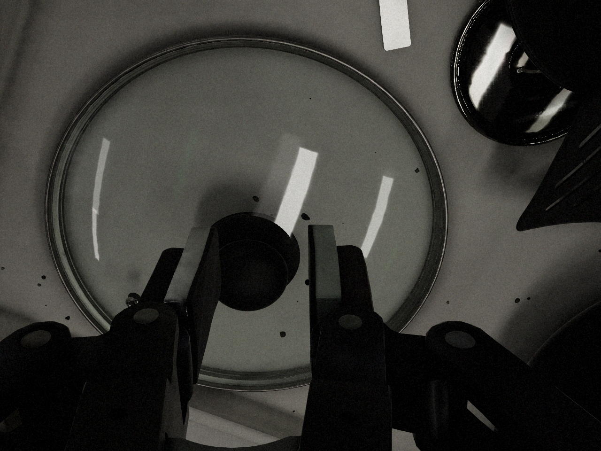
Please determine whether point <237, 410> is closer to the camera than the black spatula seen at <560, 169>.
nope

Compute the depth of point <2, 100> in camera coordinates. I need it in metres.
0.329

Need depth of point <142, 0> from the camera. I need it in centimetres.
30.9

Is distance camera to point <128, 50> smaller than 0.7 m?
yep

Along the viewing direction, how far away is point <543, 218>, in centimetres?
33.4

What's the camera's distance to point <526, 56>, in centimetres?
32.3

